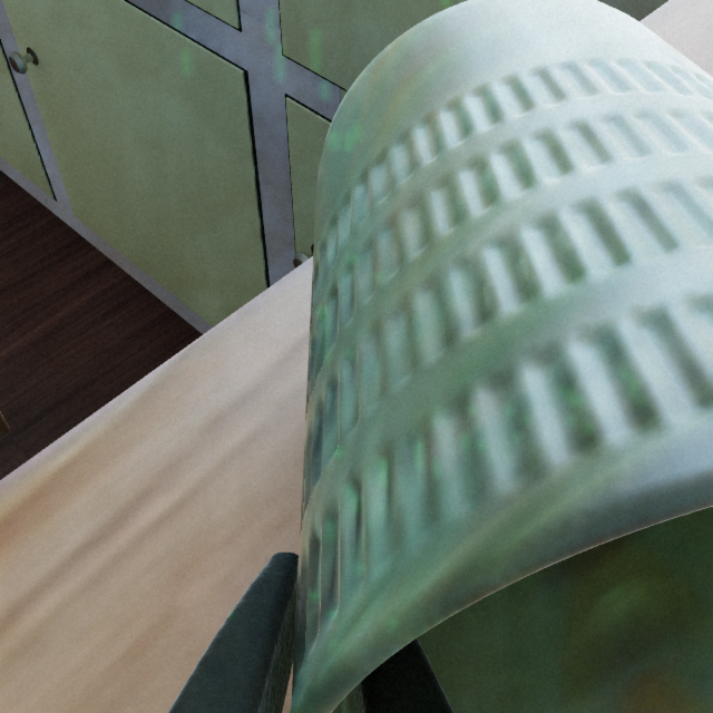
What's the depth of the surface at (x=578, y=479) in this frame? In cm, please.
Maybe 8.1 cm.
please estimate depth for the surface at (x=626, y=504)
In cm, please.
7.6 cm from the camera.
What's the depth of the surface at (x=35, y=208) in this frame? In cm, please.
Approximately 164.5 cm.
